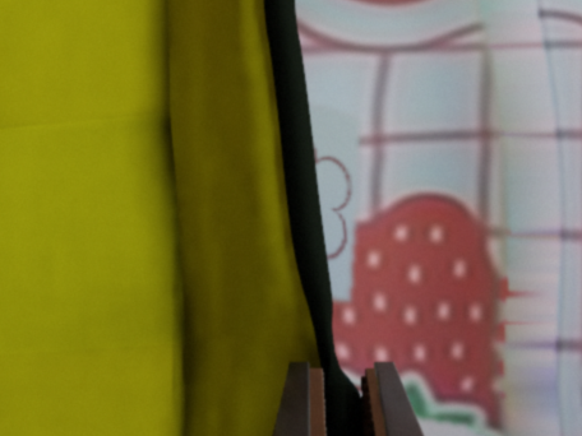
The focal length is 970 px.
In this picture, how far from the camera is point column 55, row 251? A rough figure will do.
29 centimetres
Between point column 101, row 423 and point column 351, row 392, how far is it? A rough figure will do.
10 centimetres
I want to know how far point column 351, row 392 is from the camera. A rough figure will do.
22 centimetres
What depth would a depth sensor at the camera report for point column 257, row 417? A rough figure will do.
25 centimetres
